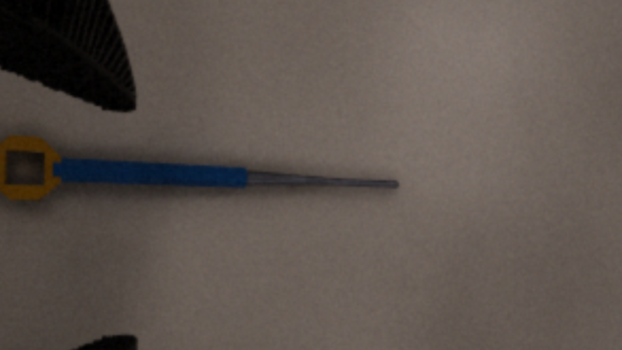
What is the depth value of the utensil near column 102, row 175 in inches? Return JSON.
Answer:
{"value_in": 9.8}
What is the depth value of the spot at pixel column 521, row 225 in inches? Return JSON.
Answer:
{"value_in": 14.6}
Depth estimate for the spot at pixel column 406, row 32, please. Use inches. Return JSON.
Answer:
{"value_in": 12.9}
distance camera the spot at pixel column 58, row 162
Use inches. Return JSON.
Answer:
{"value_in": 9.5}
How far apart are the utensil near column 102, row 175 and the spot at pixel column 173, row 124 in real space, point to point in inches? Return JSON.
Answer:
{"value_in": 1.6}
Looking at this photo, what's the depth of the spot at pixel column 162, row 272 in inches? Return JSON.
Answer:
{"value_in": 10.6}
